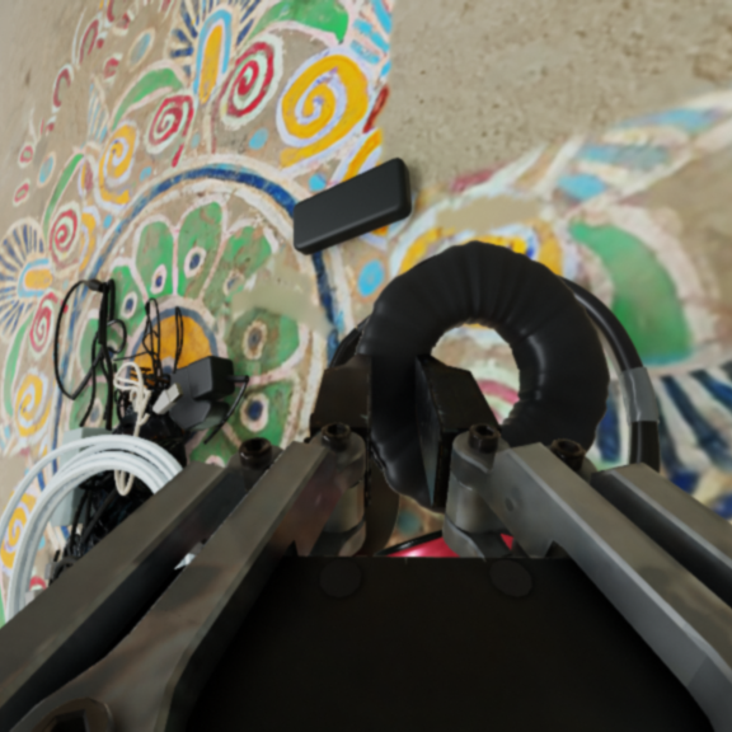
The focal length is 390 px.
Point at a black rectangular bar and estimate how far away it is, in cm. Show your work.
Pixel: (337, 212)
Endpoints: (293, 233), (410, 184)
Size in the image = √((410 - 293)² + (233 - 184)²) = 127 px
Real size ≈ 9.9 cm
Distance = focal length × real size / size in the image = 390 × 9.9 / 127 = 30.4 cm
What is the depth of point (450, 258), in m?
0.12
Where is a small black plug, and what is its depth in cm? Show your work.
Pixel: (198, 381)
Endpoints: (176, 423), (229, 359)
Size in the image = √((229 - 176)² + (423 - 359)²) = 83 px
Real size ≈ 7.2 cm
Distance = focal length × real size / size in the image = 390 × 7.2 / 83 = 33.8 cm
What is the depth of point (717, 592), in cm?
4.0
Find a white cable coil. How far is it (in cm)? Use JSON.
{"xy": [32, 526], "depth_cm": 31.1}
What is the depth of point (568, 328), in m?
0.12
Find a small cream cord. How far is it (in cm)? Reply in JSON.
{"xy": [139, 404], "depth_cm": 33.1}
